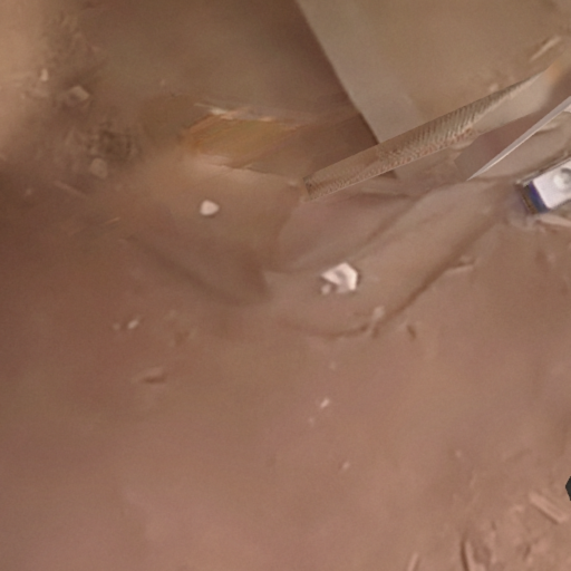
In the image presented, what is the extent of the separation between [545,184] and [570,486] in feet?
3.373

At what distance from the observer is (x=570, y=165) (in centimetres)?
101.7

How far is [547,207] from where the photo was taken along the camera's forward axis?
100.9 cm

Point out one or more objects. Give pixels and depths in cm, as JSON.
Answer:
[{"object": "white power strip", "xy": [552, 193], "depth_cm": 101.2}]

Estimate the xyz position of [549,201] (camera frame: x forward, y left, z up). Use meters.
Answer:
(1.011, -0.438, 0.140)

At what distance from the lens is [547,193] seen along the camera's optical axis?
1.012 meters

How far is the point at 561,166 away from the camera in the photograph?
101.6 centimetres

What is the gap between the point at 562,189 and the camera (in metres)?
1.013

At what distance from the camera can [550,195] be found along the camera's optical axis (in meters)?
1.011

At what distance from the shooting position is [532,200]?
1.036 metres

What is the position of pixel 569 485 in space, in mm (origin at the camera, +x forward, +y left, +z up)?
(84, -39, -28)

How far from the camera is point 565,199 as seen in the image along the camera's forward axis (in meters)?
1.012
